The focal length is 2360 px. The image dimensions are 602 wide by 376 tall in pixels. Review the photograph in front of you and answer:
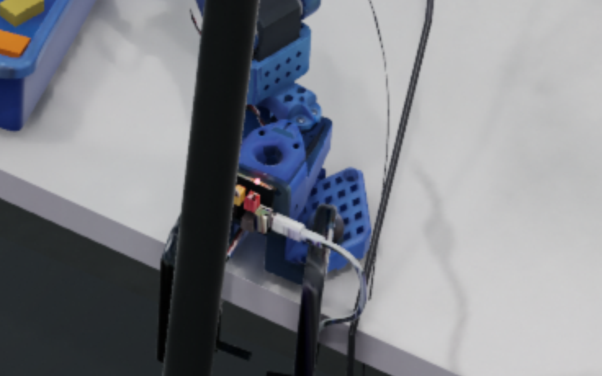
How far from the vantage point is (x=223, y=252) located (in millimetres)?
1108

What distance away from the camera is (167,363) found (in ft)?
3.771

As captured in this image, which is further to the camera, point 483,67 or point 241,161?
point 483,67

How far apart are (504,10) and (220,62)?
511 mm

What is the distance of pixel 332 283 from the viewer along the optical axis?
1.337 metres

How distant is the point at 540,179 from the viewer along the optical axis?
1.410 m

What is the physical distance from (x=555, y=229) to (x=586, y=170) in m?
0.056

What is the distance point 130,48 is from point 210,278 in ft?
1.259

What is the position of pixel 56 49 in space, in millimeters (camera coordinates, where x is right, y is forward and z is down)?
(-149, 1430, -84)

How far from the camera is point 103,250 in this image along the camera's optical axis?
236.5 centimetres

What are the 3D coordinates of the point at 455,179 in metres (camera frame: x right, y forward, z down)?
(0.092, 1.405, -0.005)

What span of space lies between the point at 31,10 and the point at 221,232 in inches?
16.49

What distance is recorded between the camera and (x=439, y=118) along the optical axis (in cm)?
144.2

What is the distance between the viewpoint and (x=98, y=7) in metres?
1.494

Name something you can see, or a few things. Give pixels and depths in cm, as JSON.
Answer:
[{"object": "yellow toy brick", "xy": [25, 5], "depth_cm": 147.1}]

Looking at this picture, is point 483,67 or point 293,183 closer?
point 293,183

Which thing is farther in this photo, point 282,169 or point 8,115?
point 8,115

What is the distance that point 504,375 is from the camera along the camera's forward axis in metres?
1.297
